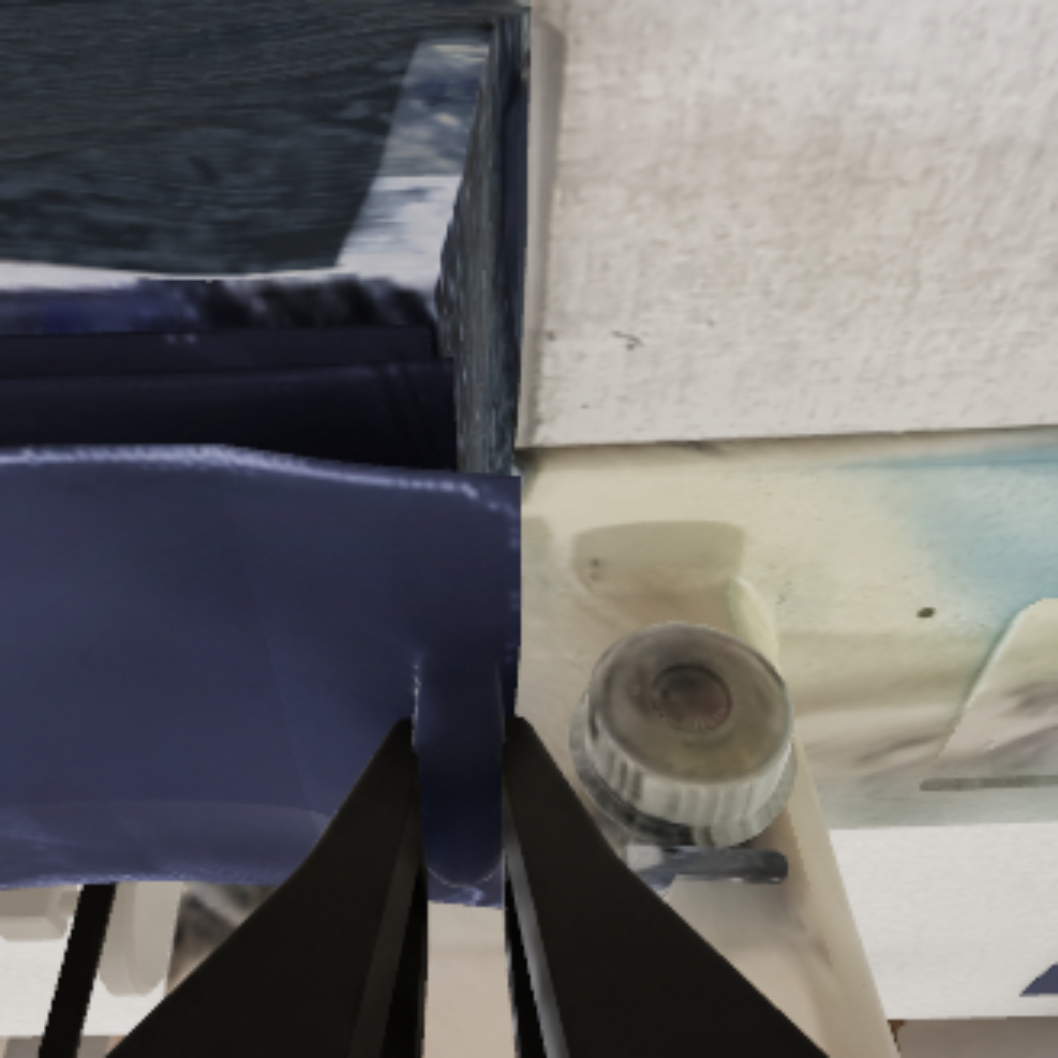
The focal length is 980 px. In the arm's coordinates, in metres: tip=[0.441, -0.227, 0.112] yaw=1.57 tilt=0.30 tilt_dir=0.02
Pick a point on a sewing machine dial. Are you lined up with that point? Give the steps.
Sewing machine dial: at (705, 776)
Where the gripper would land: (459, 664)
Gap right in the image ≈ 0.043 m
Gap up in the image ≈ -0.058 m
Image right, in the arm's axes = (cos(yaw), sin(yaw)) = (cos(1.57), sin(1.57)) = (0.001, 1.000)
Image up, in the arm's axes = (-sin(yaw), cos(yaw)) = (-1.000, 0.001)
Move = gap right · image right + gap up · image up = 0.043 · (0.001, 1.000) + (-0.058) · (-1.000, 0.001) = (0.058, 0.043) m
Target = tip + move = (0.441, -0.227) + (0.058, 0.043) = (0.499, -0.184) m
Distance to move = √(0.058² + 0.043²) = 0.072 m
Lined up (within 0.02 m)? 0.072 ≥ 0.02, so no
